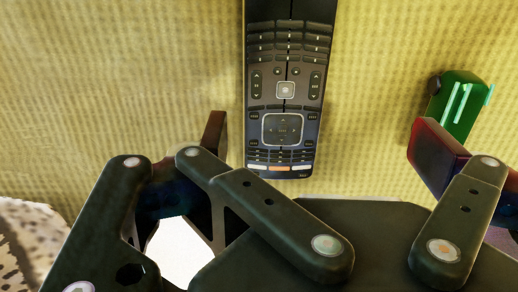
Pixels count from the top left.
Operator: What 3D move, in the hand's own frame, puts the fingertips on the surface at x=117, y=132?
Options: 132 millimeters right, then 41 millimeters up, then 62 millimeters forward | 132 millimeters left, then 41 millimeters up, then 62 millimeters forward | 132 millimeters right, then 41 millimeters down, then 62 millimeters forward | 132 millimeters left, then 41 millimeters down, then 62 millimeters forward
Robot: 132 millimeters left, then 41 millimeters down, then 62 millimeters forward
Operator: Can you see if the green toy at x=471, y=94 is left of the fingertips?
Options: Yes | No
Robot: No
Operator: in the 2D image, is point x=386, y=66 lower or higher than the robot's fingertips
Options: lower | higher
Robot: higher
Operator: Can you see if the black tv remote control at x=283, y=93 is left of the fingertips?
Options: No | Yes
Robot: Yes
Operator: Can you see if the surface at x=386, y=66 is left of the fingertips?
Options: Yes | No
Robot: No
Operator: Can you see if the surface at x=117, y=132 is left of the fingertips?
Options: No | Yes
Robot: Yes
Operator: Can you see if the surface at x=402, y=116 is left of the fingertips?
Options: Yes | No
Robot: No
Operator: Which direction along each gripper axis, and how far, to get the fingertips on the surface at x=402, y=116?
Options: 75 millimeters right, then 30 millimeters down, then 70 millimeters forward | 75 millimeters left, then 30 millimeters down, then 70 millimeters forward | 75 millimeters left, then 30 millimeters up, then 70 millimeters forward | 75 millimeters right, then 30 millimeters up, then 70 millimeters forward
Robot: 75 millimeters right, then 30 millimeters down, then 70 millimeters forward
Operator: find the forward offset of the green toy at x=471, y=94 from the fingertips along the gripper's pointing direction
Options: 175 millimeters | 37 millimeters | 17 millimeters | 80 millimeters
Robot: 37 millimeters
